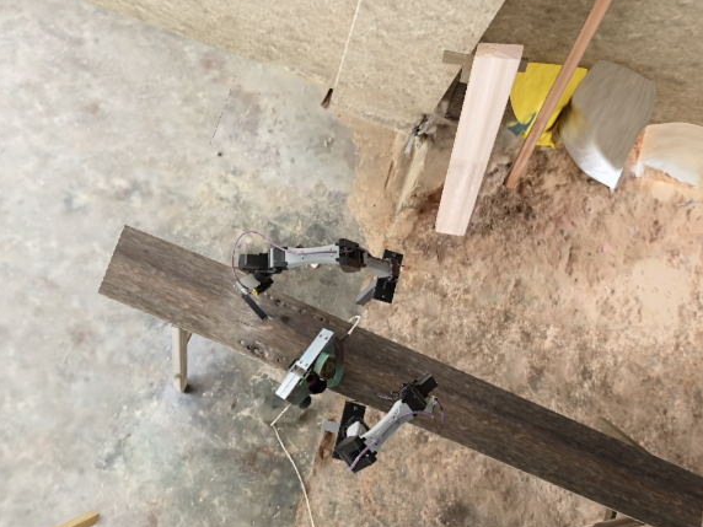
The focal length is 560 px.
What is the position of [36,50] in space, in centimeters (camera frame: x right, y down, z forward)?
(-161.9, -109.1, 290.9)

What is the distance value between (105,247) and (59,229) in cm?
23.1

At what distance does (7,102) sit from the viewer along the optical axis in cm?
281.8

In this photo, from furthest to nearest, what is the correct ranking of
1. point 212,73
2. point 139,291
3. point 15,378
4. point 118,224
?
1. point 212,73
2. point 118,224
3. point 15,378
4. point 139,291

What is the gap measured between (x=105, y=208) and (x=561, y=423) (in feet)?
7.520

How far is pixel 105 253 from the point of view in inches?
106.17

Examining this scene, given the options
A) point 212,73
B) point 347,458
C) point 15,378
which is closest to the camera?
point 347,458

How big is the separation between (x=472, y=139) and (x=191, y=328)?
1.399 m

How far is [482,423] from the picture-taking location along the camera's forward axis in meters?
2.179

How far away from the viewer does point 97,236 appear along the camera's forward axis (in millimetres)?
2712

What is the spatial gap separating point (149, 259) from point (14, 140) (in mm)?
1275

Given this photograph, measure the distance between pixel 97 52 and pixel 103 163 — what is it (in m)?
0.633

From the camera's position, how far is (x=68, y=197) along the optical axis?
274.1cm

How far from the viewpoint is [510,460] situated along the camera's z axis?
7.106 ft

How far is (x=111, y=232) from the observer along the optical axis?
2.726 metres

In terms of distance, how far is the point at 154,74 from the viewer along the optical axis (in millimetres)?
2974

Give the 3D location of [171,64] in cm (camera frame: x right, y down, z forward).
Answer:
(-95.3, -105.3, 299.9)

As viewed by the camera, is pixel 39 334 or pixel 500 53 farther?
pixel 39 334

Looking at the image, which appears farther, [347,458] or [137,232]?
[137,232]

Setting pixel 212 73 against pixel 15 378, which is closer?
pixel 15 378

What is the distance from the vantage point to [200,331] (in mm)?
2070

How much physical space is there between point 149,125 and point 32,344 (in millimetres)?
1205

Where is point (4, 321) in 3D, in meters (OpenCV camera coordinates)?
(-1.585, 0.264, 2.559)
